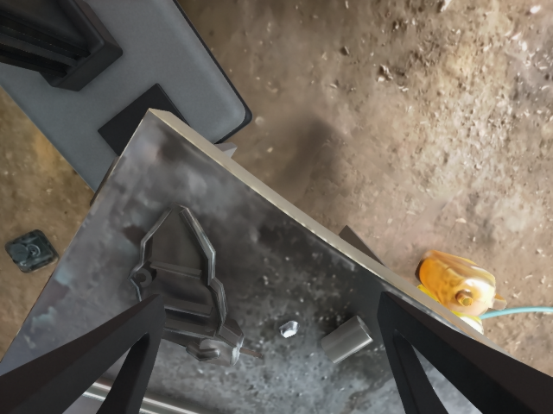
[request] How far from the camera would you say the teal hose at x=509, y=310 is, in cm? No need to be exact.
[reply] About 106 centimeters.
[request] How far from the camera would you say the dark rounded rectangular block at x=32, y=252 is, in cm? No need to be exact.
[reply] About 97 centimeters.
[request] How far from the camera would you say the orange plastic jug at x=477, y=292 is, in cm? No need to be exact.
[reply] About 82 centimeters.
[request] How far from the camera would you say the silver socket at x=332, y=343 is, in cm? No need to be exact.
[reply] About 23 centimeters.
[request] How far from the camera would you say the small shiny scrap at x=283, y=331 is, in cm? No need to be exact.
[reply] About 24 centimeters.
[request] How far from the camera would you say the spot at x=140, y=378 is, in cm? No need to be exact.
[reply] About 9 centimeters.
